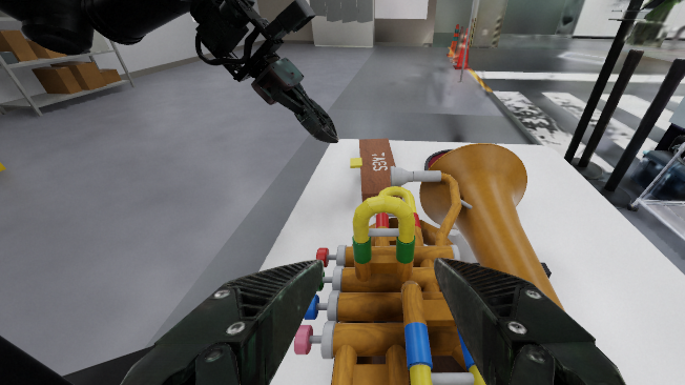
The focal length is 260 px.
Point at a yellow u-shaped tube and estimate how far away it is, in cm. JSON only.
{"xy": [365, 216], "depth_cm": 18.1}
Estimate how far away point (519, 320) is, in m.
0.082
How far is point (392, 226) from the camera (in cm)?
31.8
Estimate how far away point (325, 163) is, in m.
0.637
